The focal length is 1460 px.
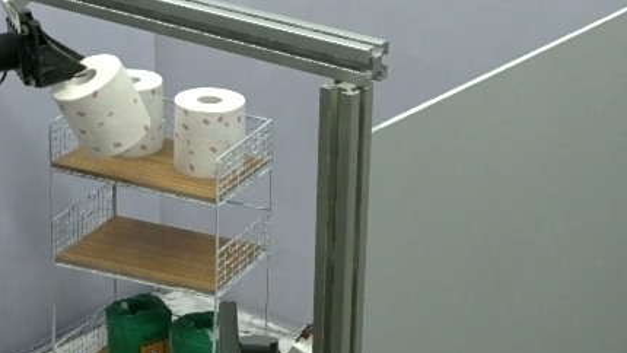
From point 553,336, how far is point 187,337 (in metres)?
1.034

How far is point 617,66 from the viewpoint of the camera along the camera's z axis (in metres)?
1.459

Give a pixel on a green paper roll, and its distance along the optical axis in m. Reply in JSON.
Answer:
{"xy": [152, 321], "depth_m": 2.475}

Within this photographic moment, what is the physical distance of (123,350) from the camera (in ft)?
8.185

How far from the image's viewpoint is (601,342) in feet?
5.333

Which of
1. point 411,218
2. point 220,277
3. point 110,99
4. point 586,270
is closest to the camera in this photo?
point 411,218

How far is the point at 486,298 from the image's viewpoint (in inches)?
53.29

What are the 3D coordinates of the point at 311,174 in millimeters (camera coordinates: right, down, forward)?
(-3, -4, 2600)

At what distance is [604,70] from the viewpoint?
4.710ft

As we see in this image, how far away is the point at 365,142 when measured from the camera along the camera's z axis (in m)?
1.104

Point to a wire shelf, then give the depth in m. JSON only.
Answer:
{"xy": [133, 250], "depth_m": 2.446}

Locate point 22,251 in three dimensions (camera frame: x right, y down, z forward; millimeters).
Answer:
(-513, 133, 2620)

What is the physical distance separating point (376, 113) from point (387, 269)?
1.291m

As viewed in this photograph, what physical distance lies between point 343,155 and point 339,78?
0.191 feet

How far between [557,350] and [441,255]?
1.074ft

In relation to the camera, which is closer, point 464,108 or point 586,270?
point 464,108

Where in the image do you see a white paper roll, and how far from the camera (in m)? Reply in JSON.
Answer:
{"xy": [91, 117], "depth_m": 2.182}

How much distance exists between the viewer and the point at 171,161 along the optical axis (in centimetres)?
238.0

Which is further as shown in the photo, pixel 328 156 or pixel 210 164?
pixel 210 164

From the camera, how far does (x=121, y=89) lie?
2.189 metres
